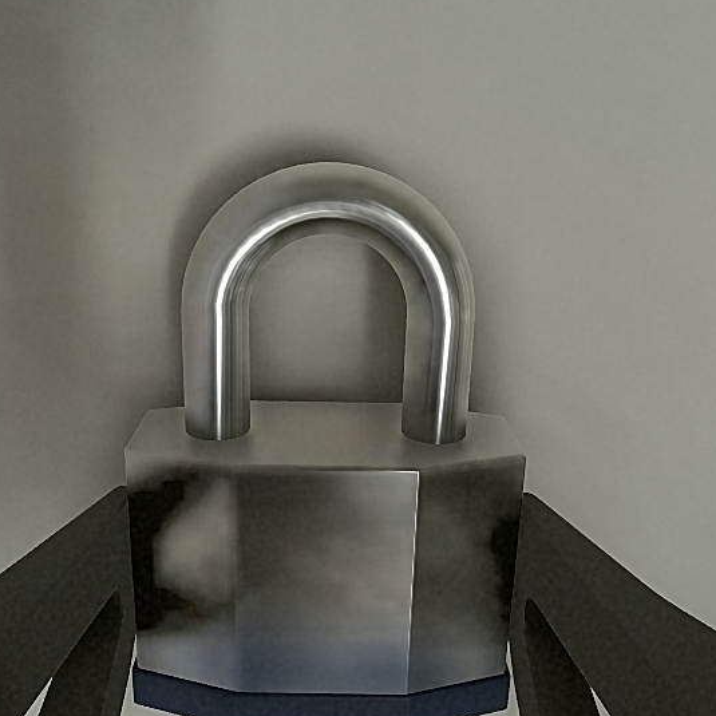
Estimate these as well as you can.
Query: What distance separates the point at (427, 594) from the camera?
A: 4.2 inches
B: 2.2 inches
C: 8.3 inches
Result: A
Query: Tell me the distance from the viewpoint to the silver padlock at (329, 530).
A: 0.6 inches
B: 2.2 inches
C: 4.1 inches
D: 1.1 inches
Result: C
Query: If I'm looking through this camera, how far away is the point at (693, 376)?
A: 9.2 inches
B: 2.9 inches
C: 1.6 inches
D: 5.1 inches
Result: D
Query: Tell me which of the point at (202, 325) and the point at (74, 439) sits nearer to the lens.
A: the point at (74, 439)
B: the point at (202, 325)
Result: B
Query: Give me the depth of the point at (518, 93).
A: 2.9 inches
B: 7.1 inches
C: 4.5 inches
D: 1.8 inches
Result: C
Query: Estimate the distance between the camera and the point at (300, 562).
A: 4.1 inches
B: 2.5 inches
C: 1.5 inches
D: 6.8 inches
Result: A
Query: What is the depth value of the point at (521, 82)?
A: 2.4 inches
B: 4.5 inches
Result: B
Query: Any idea how far the silver padlock at (329, 530) is from the point at (518, 93)?
A: 5.0 inches
B: 2.6 inches
Result: B
